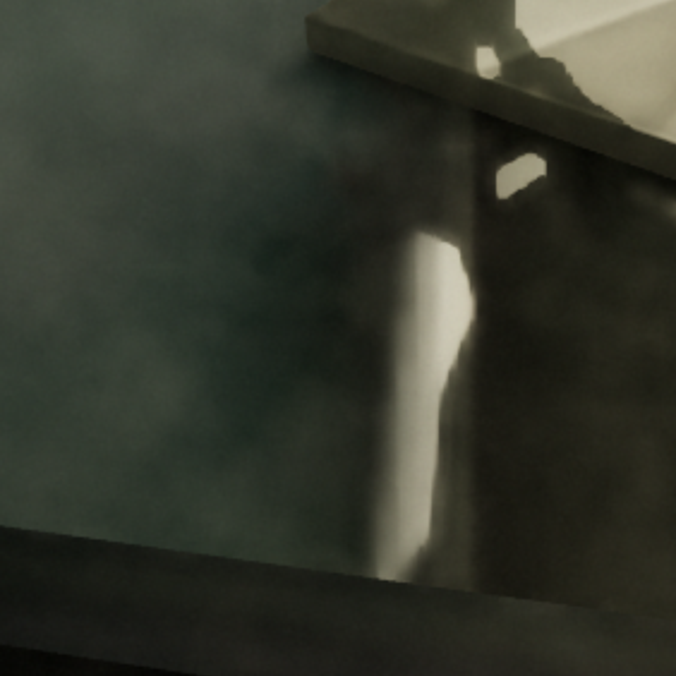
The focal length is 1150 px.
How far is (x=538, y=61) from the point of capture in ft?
0.976

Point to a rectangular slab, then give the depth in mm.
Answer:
(540, 53), 300 mm

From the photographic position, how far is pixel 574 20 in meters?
0.310

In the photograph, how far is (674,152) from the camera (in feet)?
0.876

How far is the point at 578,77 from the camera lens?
29.0 centimetres

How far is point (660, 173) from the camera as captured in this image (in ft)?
0.900

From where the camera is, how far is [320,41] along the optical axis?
1.066ft

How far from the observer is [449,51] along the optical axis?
0.997ft
